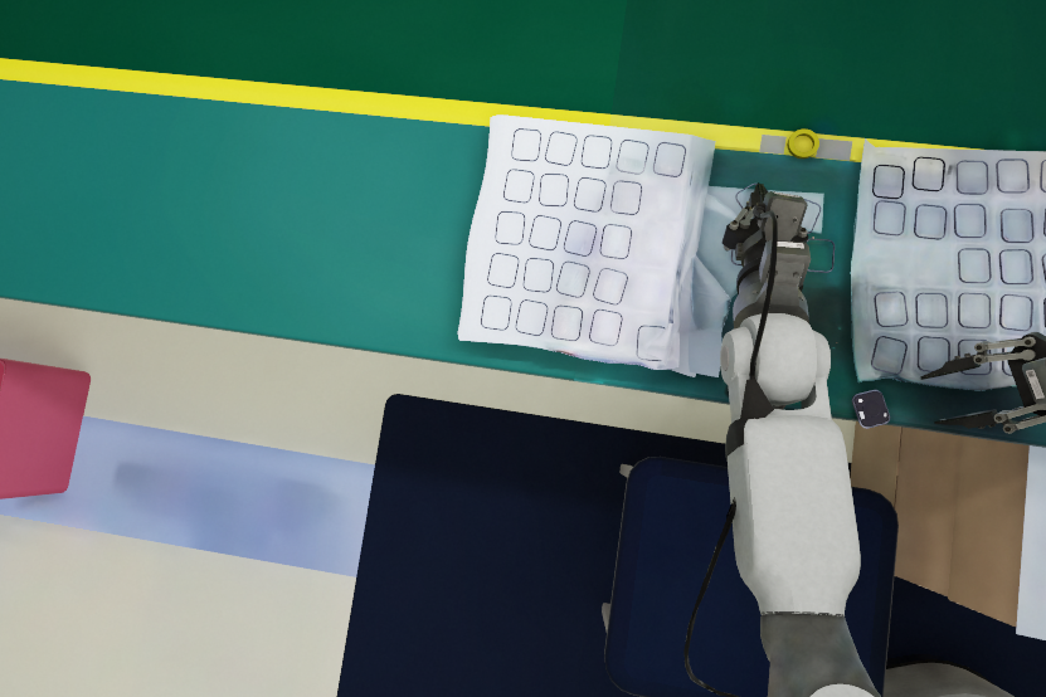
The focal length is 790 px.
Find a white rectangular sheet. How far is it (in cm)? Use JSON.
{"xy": [877, 274], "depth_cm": 97.7}
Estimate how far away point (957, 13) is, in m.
1.023
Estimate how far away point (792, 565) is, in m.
0.694
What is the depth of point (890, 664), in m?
1.533
